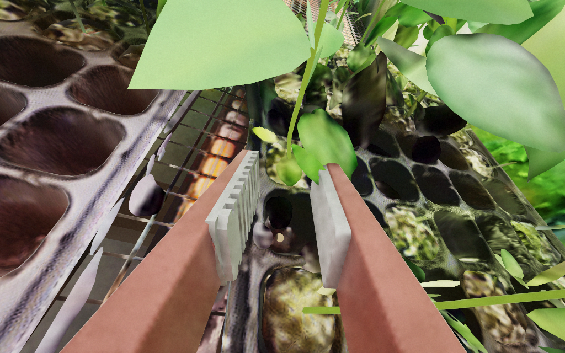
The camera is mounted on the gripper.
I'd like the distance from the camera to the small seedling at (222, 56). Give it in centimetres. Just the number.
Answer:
2.8
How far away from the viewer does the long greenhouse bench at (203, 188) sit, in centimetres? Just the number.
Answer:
14.5
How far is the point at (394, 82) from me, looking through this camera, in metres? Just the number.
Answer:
0.154
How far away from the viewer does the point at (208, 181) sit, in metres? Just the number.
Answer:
0.150
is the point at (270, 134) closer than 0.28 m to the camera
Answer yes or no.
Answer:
Yes
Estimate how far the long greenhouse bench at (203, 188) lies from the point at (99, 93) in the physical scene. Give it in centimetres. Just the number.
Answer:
9.0
